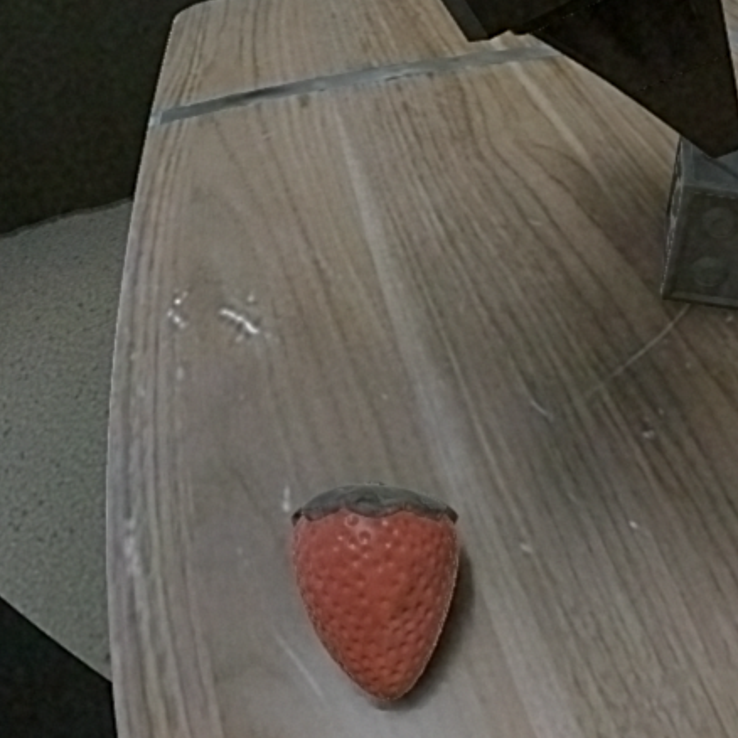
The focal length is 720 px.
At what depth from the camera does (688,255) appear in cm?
23.4

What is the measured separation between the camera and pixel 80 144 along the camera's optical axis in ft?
5.828

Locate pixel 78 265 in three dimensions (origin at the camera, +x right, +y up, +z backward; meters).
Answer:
(-0.771, 0.255, -1.785)

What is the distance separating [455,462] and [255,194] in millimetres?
177

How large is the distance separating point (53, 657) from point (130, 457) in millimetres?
272

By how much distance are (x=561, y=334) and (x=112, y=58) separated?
174.4 centimetres

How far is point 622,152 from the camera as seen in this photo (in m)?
0.321

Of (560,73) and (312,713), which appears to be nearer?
(312,713)

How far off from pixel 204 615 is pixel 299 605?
28 millimetres

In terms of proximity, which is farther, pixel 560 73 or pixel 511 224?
pixel 560 73

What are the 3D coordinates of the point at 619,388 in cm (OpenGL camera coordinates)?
(8.2, -0.7, -22.7)

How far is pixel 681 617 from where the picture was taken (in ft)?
0.566

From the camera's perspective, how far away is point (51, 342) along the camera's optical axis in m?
1.601

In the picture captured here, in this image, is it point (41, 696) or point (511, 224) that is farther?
point (41, 696)

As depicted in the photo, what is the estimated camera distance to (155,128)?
39.4 centimetres

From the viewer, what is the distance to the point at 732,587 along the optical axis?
6.88 inches

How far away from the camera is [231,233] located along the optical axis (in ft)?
1.028
